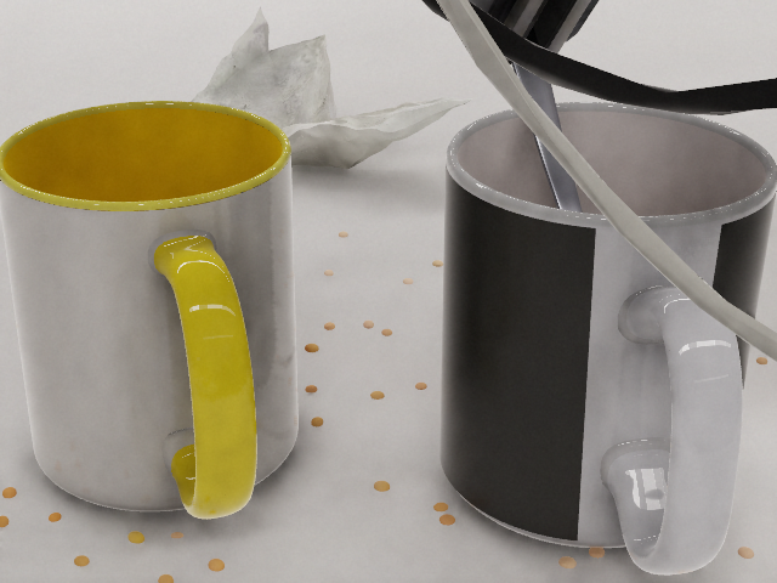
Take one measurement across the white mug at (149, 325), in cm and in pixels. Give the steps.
Real size ≈ 12.5 cm
Opposite edges: (143, 101), (154, 511)
Size in the image = √((154 − 143)² + (511 − 101)²) = 410 px
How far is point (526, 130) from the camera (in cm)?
39.7
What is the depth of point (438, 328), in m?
0.488
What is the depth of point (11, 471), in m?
0.404
